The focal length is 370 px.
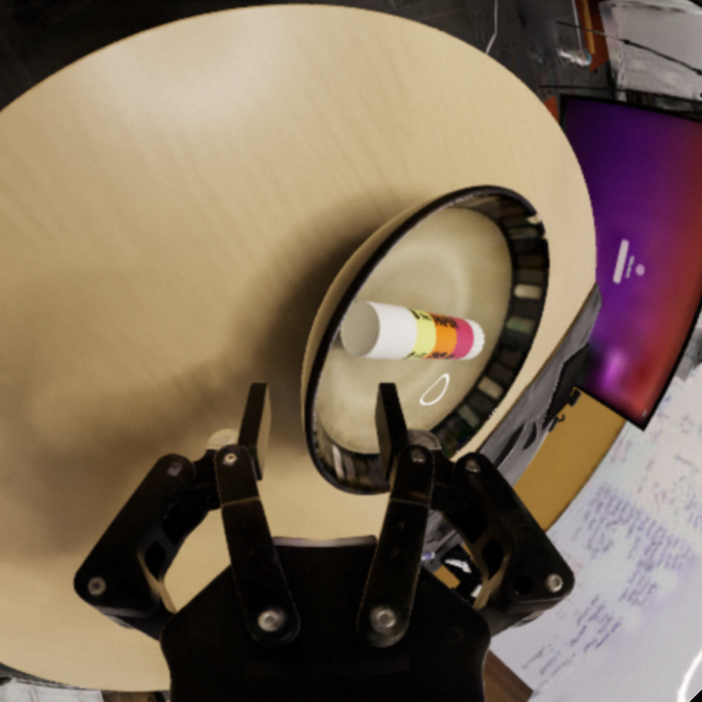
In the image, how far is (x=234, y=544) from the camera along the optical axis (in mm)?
82

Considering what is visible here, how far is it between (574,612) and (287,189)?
1.596m

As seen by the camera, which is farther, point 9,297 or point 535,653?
point 535,653

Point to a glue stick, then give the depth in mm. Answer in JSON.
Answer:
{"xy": [464, 340], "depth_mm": 230}

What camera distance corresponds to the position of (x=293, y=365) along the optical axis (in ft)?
0.698

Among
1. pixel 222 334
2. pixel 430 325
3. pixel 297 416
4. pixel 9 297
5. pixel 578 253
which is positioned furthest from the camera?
pixel 578 253

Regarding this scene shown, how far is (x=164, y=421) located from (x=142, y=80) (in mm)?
167

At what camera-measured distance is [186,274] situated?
0.150 meters

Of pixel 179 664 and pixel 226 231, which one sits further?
pixel 226 231

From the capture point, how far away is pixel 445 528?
21.39 inches

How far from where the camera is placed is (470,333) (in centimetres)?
23.7

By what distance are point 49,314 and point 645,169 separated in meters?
0.737

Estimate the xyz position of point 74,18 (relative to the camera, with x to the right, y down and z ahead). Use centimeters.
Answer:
(-55.8, -68.4, 36.6)

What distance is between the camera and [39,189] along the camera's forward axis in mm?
94

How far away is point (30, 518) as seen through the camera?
5.82 inches

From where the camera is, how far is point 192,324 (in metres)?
0.163

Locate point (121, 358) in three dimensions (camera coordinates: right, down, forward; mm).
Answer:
(-107, 5, 149)

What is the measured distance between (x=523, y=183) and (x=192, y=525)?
0.327 m
